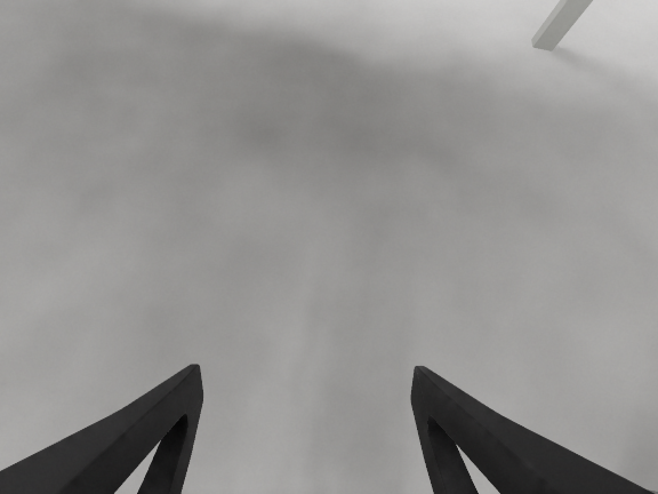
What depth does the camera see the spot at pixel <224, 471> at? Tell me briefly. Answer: 0.34 metres, roughly.
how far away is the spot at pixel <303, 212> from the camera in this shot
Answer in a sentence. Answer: I'd say 0.50 metres.
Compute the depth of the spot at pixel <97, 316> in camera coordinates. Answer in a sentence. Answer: It's 0.38 metres away.
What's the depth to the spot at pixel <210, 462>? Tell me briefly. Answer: About 0.34 metres from the camera.
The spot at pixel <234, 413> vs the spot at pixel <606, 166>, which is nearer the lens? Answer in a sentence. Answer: Pretty sure it's the spot at pixel <234, 413>.
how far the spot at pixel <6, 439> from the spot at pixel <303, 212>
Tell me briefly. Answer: Somewhere around 0.42 metres.
